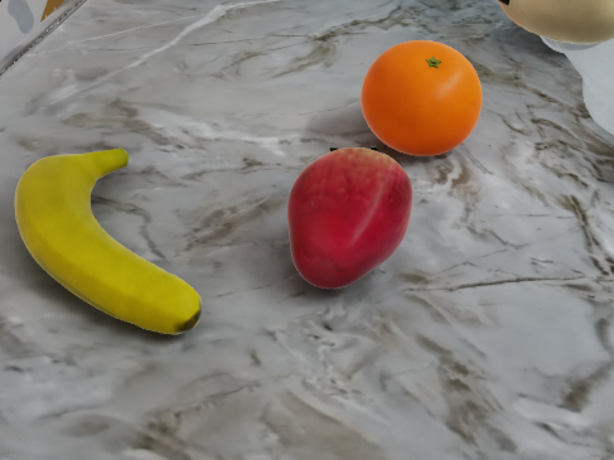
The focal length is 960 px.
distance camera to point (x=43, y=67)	26in.
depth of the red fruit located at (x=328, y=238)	17in.
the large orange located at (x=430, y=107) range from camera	21in.
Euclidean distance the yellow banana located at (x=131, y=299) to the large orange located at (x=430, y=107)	9in.
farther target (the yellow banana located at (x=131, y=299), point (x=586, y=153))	Point (x=586, y=153).
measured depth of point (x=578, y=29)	16in.
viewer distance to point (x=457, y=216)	20in.
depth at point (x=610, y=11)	16in.
